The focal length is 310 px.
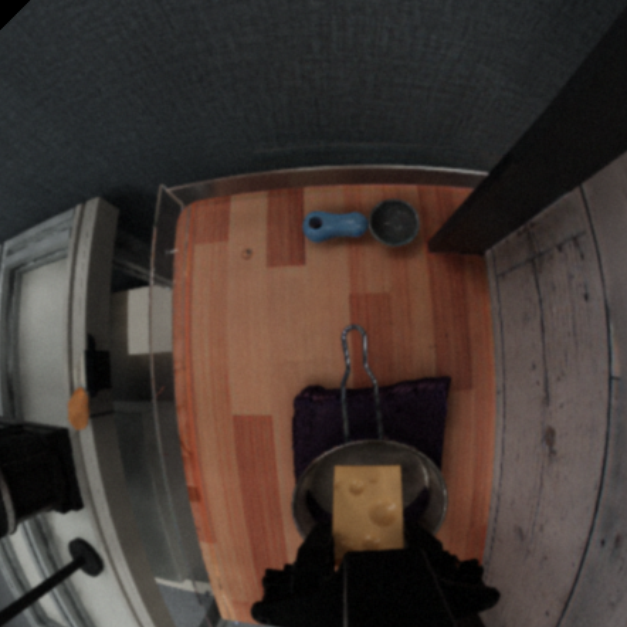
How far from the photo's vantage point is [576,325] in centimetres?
11.6

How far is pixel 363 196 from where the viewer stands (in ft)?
0.78

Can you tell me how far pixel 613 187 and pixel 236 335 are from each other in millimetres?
246

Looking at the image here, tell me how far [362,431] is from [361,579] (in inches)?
5.12

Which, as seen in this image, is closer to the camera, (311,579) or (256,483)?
(311,579)

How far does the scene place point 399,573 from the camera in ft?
0.23

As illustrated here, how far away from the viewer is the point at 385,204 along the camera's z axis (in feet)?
0.72

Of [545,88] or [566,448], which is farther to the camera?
[545,88]

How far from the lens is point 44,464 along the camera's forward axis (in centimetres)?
19.6

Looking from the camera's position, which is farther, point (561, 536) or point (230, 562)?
point (230, 562)

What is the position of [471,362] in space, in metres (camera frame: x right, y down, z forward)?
(0.118, 0.035, 0.211)

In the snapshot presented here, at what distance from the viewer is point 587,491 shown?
90 mm

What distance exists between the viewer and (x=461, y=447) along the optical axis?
0.666 ft

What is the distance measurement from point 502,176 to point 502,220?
6.1 cm

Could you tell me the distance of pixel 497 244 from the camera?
19.9 centimetres

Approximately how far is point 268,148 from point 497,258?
228mm

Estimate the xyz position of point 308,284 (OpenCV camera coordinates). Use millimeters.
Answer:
(-4, -21, 230)
